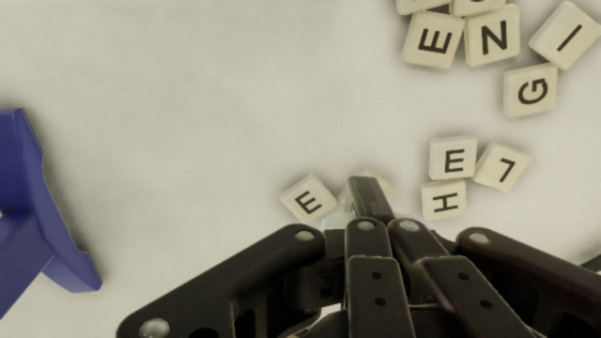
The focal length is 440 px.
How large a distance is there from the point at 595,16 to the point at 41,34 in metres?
0.213

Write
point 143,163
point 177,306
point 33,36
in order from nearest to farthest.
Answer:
point 177,306
point 33,36
point 143,163

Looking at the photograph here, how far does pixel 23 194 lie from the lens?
0.591 ft

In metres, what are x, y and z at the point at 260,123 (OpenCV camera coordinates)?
(-0.017, -0.020, 0.188)

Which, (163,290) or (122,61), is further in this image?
(163,290)

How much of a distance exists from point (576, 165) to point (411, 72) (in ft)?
0.306

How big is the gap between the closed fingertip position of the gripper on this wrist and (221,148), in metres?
0.066

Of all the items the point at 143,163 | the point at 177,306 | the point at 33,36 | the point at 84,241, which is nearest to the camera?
the point at 177,306

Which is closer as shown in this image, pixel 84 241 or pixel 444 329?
pixel 444 329

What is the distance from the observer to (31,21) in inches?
6.49

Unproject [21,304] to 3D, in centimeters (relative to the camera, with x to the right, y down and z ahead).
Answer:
(-15.4, 7.5, 24.0)

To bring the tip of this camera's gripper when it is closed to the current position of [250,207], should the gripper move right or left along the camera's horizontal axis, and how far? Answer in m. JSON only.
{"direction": "left", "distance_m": 0.047}

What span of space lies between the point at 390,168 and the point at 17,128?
159 mm

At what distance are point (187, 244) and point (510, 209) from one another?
0.529ft

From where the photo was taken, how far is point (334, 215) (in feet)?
0.464

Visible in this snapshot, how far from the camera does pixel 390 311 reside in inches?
3.34

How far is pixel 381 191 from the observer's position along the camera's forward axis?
0.504 ft

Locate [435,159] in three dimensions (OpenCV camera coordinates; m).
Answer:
(0.059, -0.004, 0.192)

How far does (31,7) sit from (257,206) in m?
0.121

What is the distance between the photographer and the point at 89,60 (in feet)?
0.567

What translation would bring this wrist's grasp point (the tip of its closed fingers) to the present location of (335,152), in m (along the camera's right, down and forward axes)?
(-0.007, -0.020, 0.024)

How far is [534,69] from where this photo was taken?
173 millimetres

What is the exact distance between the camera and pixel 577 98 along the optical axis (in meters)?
0.184

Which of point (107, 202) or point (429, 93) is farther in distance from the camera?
point (107, 202)

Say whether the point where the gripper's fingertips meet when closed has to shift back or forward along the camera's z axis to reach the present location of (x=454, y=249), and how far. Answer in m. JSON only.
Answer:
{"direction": "back", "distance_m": 0.049}

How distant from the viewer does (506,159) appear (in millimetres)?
192

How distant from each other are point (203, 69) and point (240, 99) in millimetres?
19
